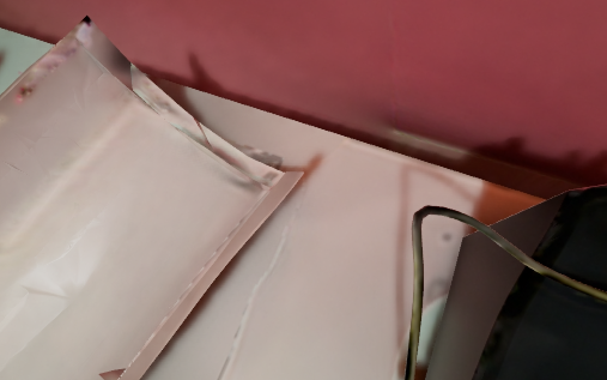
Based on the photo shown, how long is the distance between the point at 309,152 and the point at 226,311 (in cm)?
6.8

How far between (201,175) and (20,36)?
5.72 inches

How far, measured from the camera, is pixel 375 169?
0.446 feet

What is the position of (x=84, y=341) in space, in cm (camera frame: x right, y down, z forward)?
(-7.9, 5.4, 11.9)

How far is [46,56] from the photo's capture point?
109 millimetres

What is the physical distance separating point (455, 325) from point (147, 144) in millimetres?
126

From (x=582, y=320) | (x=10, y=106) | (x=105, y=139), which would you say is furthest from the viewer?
(x=105, y=139)

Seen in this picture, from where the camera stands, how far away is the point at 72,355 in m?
0.118

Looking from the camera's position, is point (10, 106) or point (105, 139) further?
point (105, 139)

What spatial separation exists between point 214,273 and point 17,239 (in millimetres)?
87

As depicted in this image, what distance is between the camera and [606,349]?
0.069 m

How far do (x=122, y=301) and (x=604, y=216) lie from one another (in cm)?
13.9

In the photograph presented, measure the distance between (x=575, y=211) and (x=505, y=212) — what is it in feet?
0.179

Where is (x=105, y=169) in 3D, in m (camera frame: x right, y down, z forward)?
(-0.078, -0.008, 0.133)

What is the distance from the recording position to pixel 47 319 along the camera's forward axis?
0.124 metres

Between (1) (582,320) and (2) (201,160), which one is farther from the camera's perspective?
(2) (201,160)

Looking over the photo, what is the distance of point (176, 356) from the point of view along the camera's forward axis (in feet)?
0.389

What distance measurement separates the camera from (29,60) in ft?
0.578

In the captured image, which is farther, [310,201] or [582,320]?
[310,201]

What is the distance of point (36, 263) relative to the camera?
0.125m

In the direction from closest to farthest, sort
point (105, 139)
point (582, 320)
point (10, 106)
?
point (582, 320), point (10, 106), point (105, 139)

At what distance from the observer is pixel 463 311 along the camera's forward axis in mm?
99

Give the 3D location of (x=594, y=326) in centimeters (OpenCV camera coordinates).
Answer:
(5.5, 2.6, 7.1)
